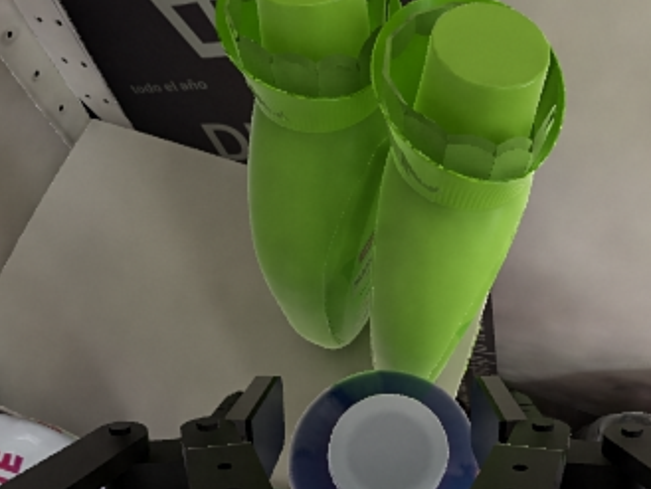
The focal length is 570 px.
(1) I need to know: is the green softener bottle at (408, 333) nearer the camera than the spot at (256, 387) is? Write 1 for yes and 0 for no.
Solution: 0
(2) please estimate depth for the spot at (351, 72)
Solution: 189 millimeters
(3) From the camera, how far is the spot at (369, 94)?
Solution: 200 millimeters
